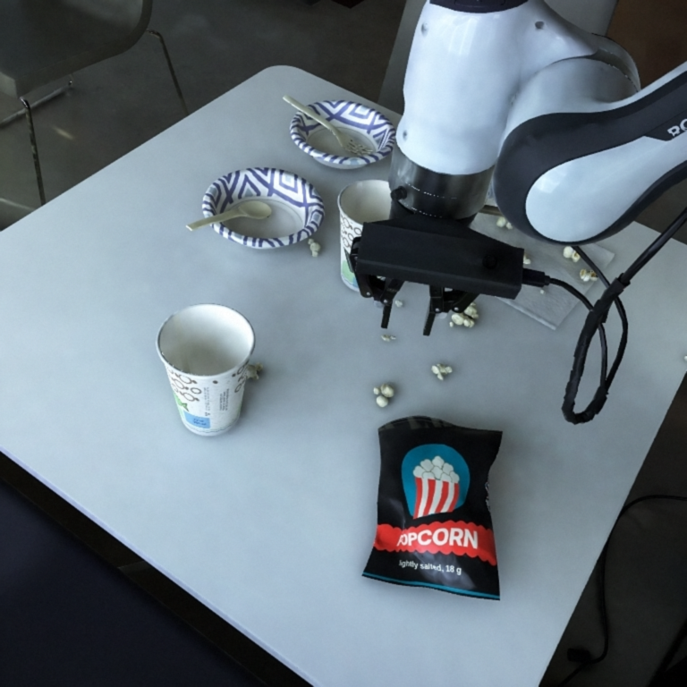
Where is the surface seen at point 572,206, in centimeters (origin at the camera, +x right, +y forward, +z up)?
(14.8, 48.7, 8.9)

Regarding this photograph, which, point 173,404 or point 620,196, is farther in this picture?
point 173,404

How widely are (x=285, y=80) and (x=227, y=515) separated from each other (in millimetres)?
763

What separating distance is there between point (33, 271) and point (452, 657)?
61.7cm

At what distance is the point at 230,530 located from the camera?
68.6 centimetres

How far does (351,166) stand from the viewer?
1.048m

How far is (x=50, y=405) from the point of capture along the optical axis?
0.754m

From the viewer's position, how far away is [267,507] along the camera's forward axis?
0.705m

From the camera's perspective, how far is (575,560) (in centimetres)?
70.3

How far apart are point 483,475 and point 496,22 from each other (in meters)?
0.385

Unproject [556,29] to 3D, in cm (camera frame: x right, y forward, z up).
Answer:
(14.9, 52.5, 21.9)

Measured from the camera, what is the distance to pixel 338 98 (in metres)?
1.177

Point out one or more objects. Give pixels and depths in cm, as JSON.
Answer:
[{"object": "chair", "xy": [45, 50], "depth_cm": 170.5}, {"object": "paper cup", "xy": [192, 354], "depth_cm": 74.6}, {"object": "black popcorn bag", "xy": [426, 498], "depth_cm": 68.3}, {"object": "spoon", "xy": [262, 211], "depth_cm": 97.7}]

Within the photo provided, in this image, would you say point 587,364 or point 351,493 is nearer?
point 351,493

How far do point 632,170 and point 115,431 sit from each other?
0.526 meters

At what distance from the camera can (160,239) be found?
928 mm

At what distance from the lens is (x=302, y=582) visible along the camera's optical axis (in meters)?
0.661
